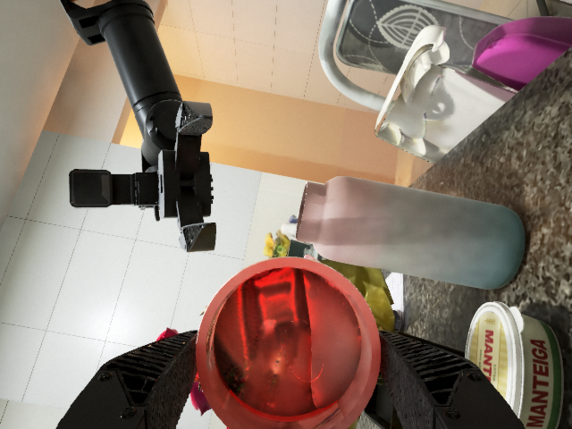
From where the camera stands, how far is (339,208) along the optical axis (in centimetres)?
40.5

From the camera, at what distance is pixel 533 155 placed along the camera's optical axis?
0.431 meters

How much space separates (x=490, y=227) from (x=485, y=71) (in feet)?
0.809

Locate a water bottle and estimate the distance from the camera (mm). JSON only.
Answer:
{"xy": [412, 245], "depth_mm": 406}

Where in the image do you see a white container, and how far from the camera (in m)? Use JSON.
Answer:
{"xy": [423, 116], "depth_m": 0.649}

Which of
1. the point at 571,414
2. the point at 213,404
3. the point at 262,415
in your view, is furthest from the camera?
the point at 571,414

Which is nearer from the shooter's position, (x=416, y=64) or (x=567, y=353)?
(x=567, y=353)

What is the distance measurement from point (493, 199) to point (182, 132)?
0.396 meters

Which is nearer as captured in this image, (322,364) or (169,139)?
(322,364)

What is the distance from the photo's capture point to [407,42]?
0.627 metres

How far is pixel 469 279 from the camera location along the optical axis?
426 millimetres

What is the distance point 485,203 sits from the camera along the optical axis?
1.444 feet

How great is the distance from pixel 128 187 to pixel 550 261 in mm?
481

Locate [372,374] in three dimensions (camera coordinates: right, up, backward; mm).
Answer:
(38, -70, -165)

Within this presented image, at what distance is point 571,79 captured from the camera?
39.2cm

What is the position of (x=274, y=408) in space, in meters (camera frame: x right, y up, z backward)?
(-0.006, -0.099, -0.193)

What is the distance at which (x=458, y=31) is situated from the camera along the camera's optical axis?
0.585 m

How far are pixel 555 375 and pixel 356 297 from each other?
0.906 ft

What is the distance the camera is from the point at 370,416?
463 millimetres
